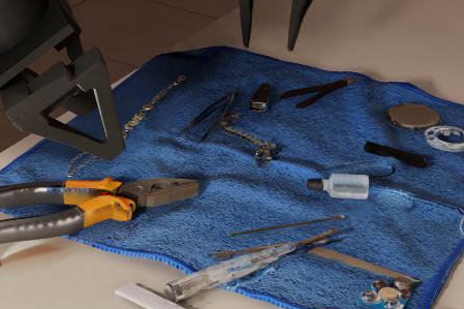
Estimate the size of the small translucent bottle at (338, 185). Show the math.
Actual span ≈ 3.1 cm
Edges: (323, 184), (368, 187)
Span in the image = sqrt((368 - 323)^2 + (187 - 184)^2) = 45 px
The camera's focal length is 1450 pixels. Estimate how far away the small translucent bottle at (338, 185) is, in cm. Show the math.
Depth = focal length * actual span / span in the image = 1450 * 3.1 / 45 = 99.9 cm
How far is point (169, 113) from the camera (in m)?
1.124
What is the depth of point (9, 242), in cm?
94.9
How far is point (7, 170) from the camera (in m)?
1.041
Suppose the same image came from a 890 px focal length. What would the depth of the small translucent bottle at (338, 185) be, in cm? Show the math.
Depth = focal length * actual span / span in the image = 890 * 3.1 / 45 = 61.3 cm
